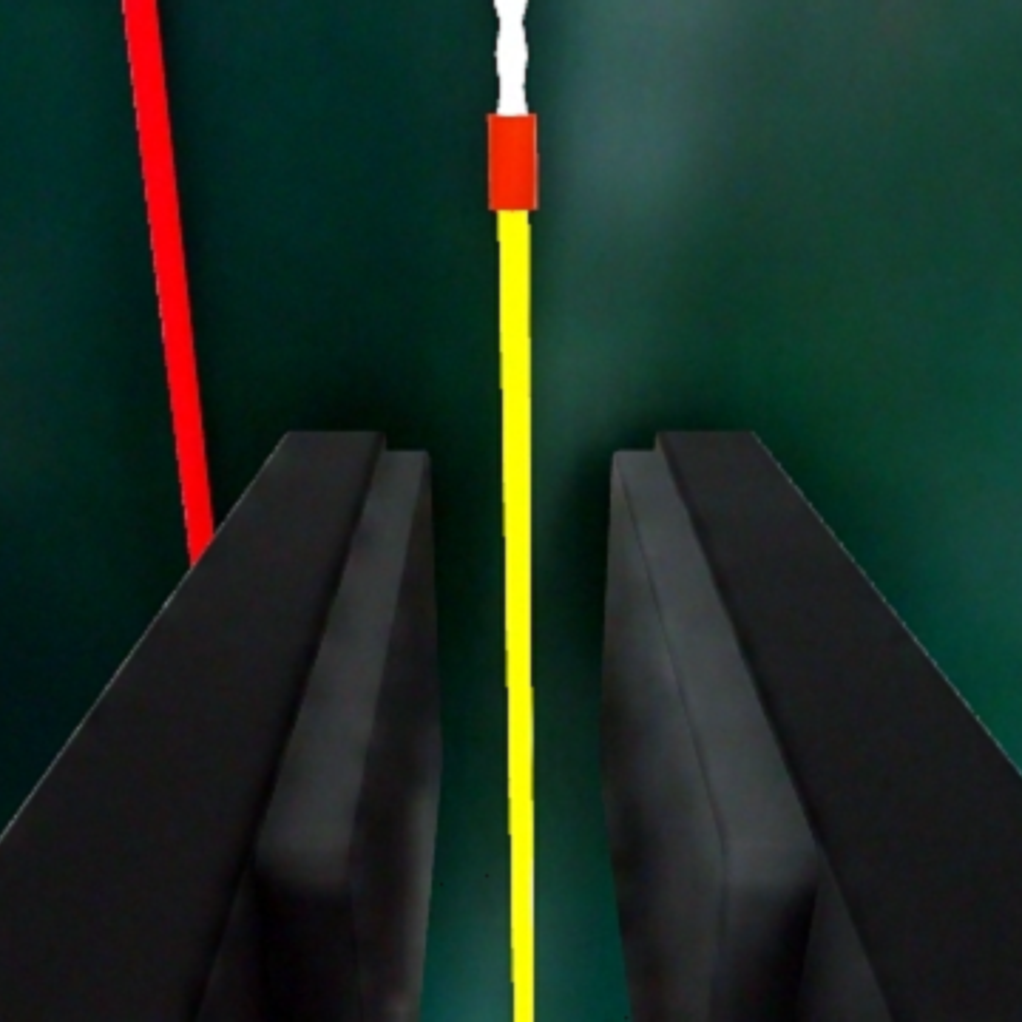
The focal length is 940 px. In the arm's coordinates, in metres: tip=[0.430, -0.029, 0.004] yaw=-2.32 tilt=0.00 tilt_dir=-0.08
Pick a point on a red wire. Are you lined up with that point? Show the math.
Red wire: pixel (163, 217)
Where the gripper would land: (519, 583)
Error right in the picture ≈ -0.023 m
Error up in the picture ≈ 0.028 m
Picture right, in the arm's axes = (cos(yaw), sin(yaw)) = (cos(-2.32), sin(-2.32)) = (-0.681, -0.732)
Picture up, in the arm's axes = (-sin(yaw), cos(yaw)) = (0.732, -0.681)
Move = error right * picture right + error up * picture up = -0.023 * (-0.681, -0.732) + 0.028 * (0.732, -0.681) = (0.036, -0.002) m
Goal = tip + move = (0.430, -0.029) + (0.036, -0.002) = (0.466, -0.031) m
Distance to move = sqrt(0.036^2 + (-0.002)^2) = 0.036 m
Lined up (within 0.02 m)? 0.036 >= 0.02, so no
